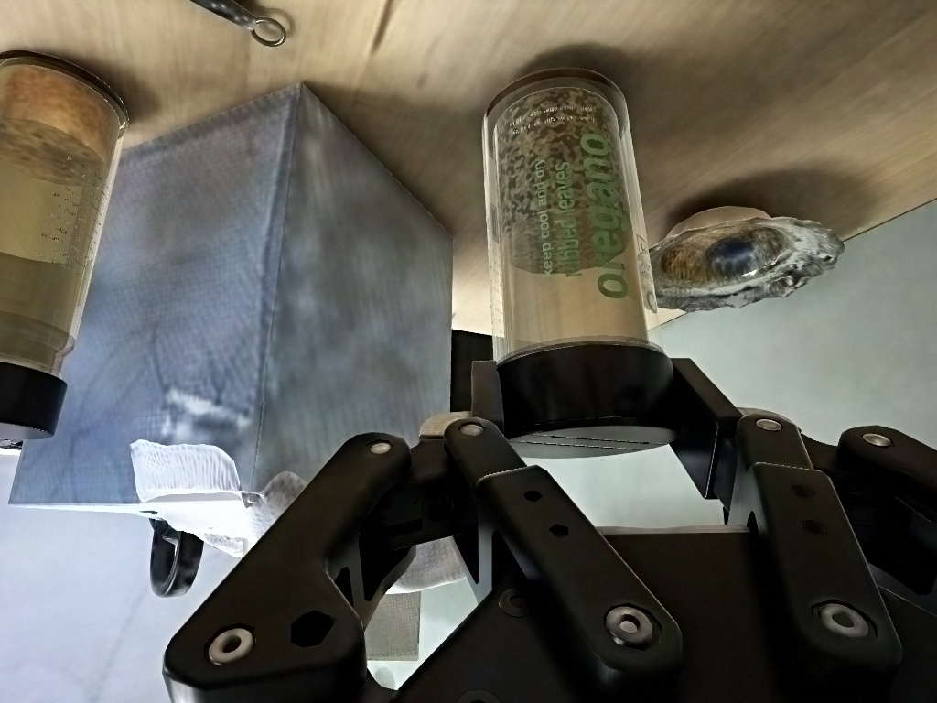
[INFO] the whisk horizontal offset from tool tip: left 93 millimetres
[INFO] tool tip to the small dish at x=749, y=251: 162 millimetres
[INFO] the whisk vertical offset from gripper line, tool frame: up 98 millimetres
